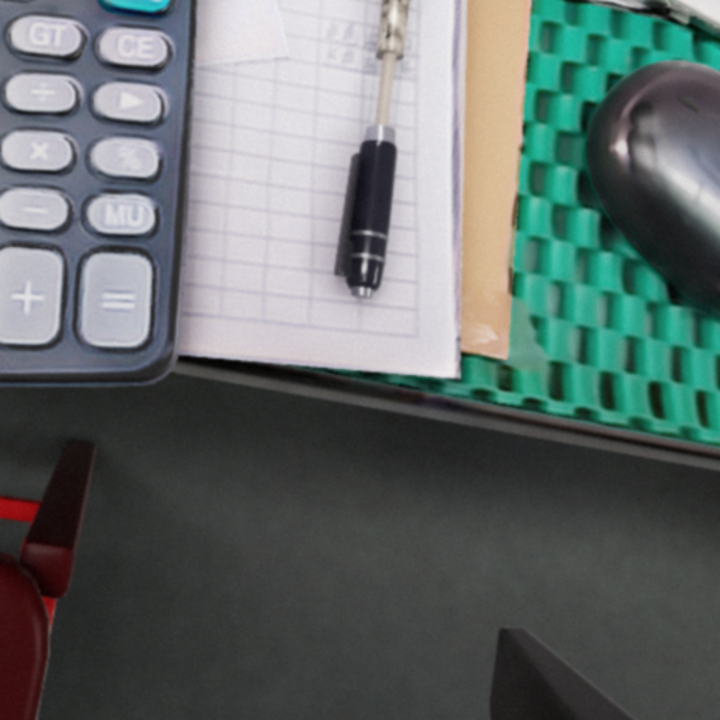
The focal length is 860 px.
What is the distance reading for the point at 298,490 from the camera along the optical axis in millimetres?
1057

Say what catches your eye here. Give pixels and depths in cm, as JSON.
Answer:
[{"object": "black pen", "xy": [375, 152], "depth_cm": 24.0}]

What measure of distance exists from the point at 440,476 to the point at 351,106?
0.917 meters

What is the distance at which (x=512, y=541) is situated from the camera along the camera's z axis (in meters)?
1.173

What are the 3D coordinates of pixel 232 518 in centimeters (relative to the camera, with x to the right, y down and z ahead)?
(-15.2, 17.8, 102.1)

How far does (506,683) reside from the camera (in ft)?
0.385

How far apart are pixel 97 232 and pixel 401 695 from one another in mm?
992

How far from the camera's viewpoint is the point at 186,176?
8.21 inches

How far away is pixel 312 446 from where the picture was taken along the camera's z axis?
3.499 ft

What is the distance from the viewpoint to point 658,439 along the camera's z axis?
30.8 centimetres

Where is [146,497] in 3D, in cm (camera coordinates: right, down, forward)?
(-24.3, 15.2, 97.9)

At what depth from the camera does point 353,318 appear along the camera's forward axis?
245 millimetres

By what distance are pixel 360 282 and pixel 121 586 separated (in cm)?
81.8

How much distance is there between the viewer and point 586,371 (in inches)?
11.56
